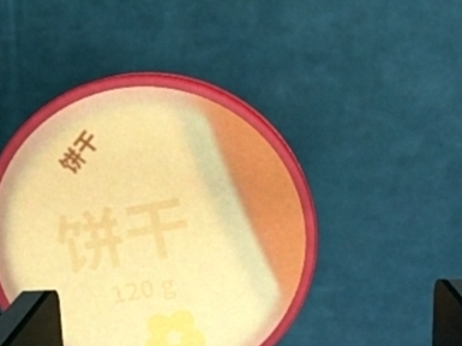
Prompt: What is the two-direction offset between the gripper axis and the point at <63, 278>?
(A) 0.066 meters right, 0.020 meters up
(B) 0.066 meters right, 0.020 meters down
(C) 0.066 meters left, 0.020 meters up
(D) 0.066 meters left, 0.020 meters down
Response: D

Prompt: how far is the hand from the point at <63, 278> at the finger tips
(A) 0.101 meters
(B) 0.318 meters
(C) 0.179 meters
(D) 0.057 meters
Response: A

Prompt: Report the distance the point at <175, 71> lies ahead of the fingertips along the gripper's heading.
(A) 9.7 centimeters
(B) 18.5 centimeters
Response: B

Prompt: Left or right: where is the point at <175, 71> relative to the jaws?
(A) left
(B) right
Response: A

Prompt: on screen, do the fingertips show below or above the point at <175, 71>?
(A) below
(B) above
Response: A

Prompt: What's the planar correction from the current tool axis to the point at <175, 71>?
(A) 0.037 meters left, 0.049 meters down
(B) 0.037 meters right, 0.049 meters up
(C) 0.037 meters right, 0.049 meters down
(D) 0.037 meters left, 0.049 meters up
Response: D

